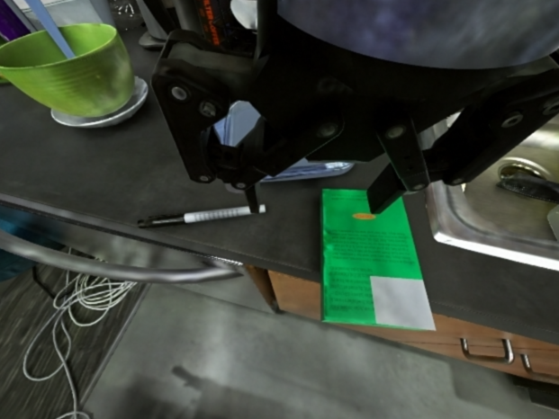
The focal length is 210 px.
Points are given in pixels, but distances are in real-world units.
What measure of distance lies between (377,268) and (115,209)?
28.9 centimetres

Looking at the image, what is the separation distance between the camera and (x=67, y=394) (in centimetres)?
83.0

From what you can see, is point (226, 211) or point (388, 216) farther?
point (226, 211)

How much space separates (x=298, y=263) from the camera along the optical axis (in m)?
0.201

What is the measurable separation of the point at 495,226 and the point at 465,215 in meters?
0.028

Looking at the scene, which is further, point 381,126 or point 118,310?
point 118,310

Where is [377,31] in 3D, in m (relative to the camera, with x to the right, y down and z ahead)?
(0.016, -0.029, 0.033)

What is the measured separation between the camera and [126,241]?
290mm

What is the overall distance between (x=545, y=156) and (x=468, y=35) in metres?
0.679

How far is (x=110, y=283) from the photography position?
1.019 meters

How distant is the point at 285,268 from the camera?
0.702 feet

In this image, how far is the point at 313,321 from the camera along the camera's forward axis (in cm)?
92.9

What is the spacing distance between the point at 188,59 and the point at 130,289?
1.266 meters

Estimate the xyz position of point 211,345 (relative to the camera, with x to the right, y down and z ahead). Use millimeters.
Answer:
(-291, 595, 896)

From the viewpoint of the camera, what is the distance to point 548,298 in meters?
0.177

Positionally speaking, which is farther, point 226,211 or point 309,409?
point 309,409

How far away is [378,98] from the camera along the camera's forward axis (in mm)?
70
